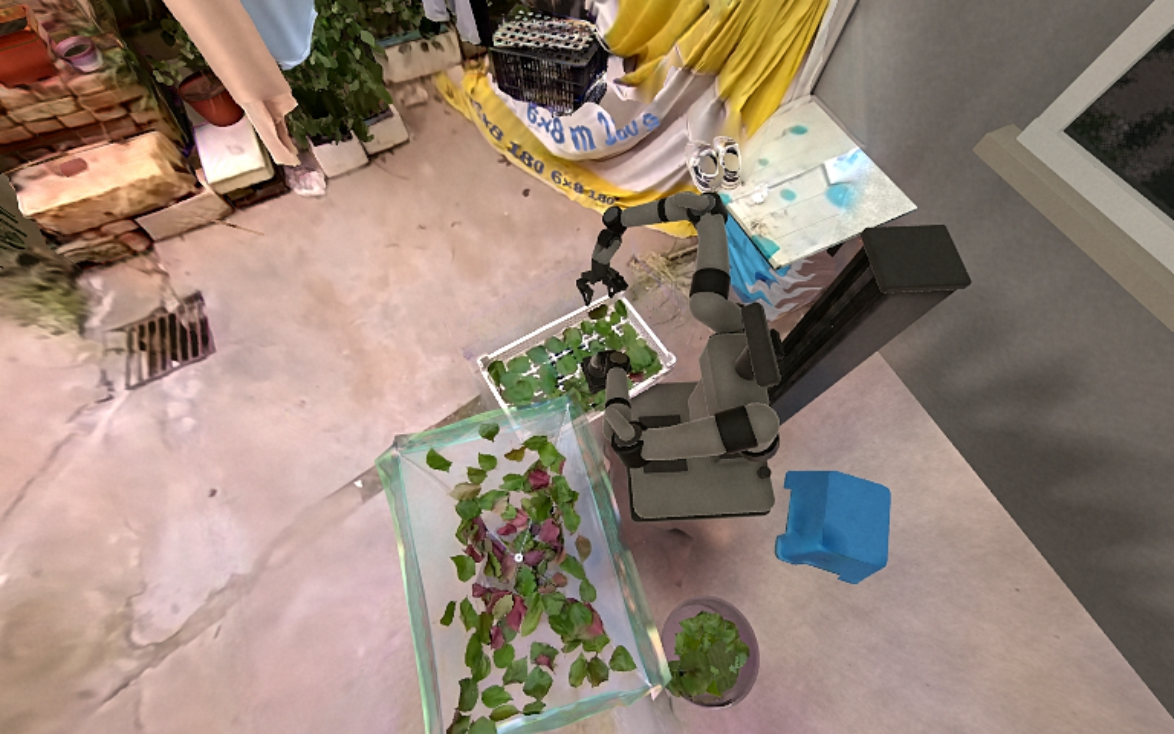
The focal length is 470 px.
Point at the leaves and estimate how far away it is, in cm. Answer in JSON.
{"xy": [711, 672], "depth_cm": 141.2}
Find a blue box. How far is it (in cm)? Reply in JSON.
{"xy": [850, 516], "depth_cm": 149.4}
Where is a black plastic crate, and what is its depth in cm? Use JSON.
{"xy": [590, 92], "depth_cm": 246.8}
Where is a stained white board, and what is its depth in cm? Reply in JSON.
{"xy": [815, 188], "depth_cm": 162.4}
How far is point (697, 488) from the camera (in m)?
1.565
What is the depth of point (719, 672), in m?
1.412
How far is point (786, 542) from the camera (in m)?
1.633
